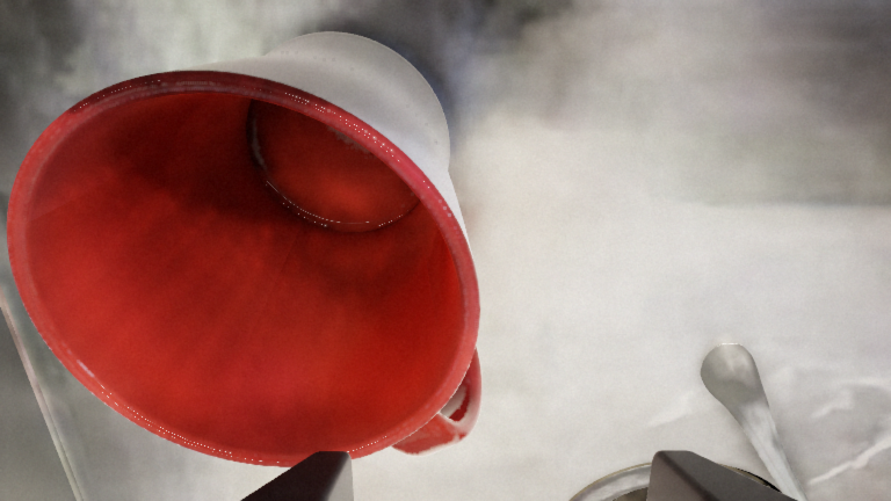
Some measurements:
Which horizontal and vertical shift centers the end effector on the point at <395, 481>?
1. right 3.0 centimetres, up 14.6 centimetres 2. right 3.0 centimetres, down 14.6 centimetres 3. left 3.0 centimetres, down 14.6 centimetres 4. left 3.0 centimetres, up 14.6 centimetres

3.

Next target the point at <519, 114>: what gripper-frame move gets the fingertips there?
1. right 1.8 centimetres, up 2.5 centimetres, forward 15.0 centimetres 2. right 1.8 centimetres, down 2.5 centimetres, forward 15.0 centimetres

1.

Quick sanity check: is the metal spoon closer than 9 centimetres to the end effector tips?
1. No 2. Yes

1.

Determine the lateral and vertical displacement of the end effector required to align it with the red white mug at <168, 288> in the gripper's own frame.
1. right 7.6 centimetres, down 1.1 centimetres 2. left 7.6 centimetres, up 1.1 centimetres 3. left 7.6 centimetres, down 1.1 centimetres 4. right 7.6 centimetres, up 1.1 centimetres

3.

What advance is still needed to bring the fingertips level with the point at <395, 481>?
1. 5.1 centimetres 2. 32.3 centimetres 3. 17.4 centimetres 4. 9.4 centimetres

3.

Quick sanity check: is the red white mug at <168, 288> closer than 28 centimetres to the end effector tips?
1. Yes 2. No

1.

